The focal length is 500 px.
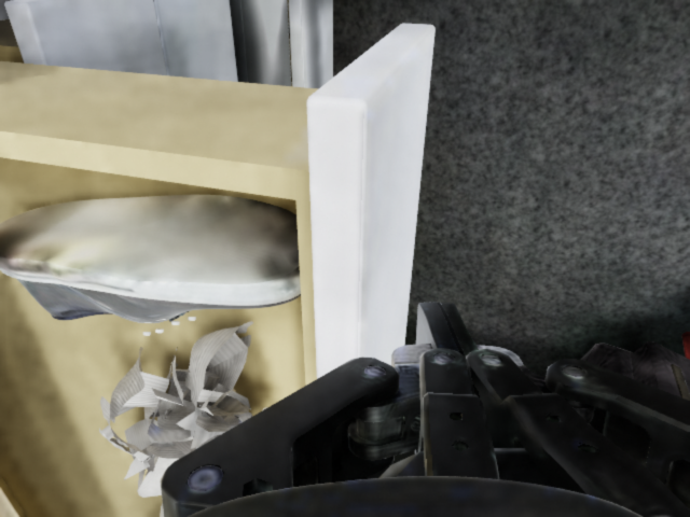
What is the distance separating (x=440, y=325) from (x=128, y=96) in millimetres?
213

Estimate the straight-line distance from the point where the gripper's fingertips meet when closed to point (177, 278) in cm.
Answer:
14.9

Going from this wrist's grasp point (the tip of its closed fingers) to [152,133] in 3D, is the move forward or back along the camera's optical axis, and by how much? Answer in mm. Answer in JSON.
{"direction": "forward", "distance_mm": 49}

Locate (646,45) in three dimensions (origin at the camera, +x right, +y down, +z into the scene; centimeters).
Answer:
(48.4, -34.2, 80.9)

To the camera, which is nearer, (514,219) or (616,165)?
(616,165)

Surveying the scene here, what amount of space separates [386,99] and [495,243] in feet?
3.15

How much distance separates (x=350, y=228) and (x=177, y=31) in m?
0.41

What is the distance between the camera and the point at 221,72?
579 millimetres

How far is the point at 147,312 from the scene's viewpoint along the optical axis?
1.000ft

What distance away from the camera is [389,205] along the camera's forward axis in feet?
0.71

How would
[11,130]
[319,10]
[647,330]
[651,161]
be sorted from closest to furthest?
1. [11,130]
2. [319,10]
3. [651,161]
4. [647,330]

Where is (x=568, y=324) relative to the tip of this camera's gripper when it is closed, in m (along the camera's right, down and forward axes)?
(0.475, 0.126, 0.966)

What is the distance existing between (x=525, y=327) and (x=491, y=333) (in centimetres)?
8.1

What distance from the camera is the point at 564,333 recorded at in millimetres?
1154

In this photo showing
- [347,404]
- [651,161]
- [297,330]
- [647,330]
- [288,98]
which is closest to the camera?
[347,404]

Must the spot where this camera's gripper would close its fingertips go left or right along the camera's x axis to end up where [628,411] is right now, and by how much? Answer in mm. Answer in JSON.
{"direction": "right", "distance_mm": 31}

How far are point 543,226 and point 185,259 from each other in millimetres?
899

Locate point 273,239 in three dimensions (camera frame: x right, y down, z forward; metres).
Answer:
(-0.042, -0.011, 0.296)

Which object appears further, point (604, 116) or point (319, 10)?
point (604, 116)

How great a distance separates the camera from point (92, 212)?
34.4 cm

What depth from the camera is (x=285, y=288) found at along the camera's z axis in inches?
10.70

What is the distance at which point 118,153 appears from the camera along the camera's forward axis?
0.21 meters

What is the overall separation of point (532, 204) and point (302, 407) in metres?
0.99

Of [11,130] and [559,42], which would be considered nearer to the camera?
[11,130]

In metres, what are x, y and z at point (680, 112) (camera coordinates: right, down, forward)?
(0.564, -0.245, 0.846)

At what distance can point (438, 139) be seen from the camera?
39.11 inches

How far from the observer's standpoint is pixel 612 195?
0.95 meters
